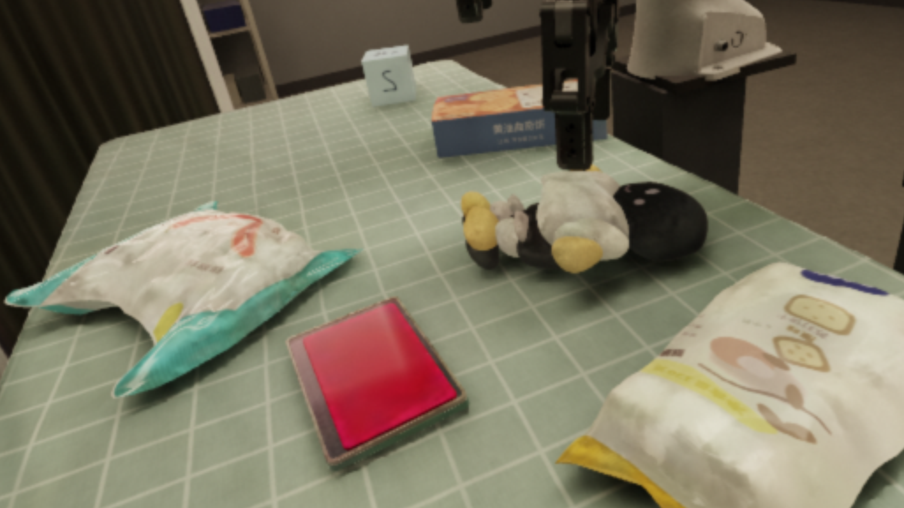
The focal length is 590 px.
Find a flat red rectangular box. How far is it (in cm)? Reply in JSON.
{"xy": [356, 399], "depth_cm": 35.0}
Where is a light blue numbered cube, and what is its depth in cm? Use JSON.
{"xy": [400, 82], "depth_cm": 89.1}
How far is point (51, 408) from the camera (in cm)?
39.6
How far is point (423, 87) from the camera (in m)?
0.975
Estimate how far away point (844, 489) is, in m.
0.250
